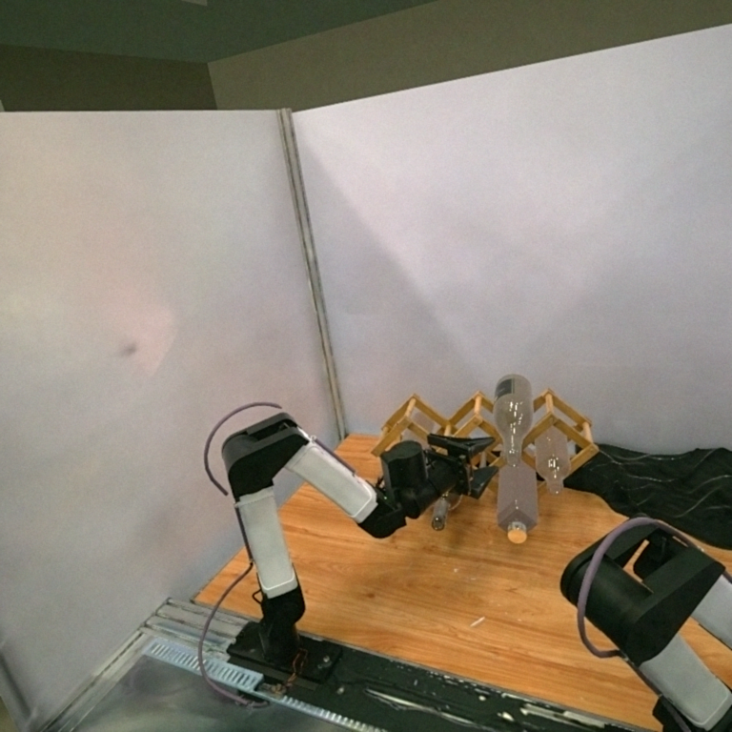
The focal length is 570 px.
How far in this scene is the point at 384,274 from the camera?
1.512 metres

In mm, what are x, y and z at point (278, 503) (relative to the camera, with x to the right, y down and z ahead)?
(-230, 363, 1506)

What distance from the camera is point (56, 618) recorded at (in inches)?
37.50

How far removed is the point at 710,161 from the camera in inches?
43.89

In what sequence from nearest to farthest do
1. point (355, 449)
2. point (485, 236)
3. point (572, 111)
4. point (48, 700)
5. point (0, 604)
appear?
point (0, 604), point (48, 700), point (572, 111), point (485, 236), point (355, 449)

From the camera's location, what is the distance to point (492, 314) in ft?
4.674

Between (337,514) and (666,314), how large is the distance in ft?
2.854

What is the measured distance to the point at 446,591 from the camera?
3.524 ft

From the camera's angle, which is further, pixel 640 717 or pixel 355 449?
pixel 355 449

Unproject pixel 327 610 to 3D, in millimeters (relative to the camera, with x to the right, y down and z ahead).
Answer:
(-73, 460, 1074)

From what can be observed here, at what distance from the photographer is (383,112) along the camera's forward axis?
1353mm

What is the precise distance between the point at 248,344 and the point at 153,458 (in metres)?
0.367

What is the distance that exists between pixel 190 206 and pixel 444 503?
32.00 inches

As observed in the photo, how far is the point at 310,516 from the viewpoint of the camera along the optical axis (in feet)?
4.483

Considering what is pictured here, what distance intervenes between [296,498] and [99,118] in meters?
0.936

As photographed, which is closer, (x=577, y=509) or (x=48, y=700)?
(x=48, y=700)

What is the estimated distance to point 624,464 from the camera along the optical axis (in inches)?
52.12
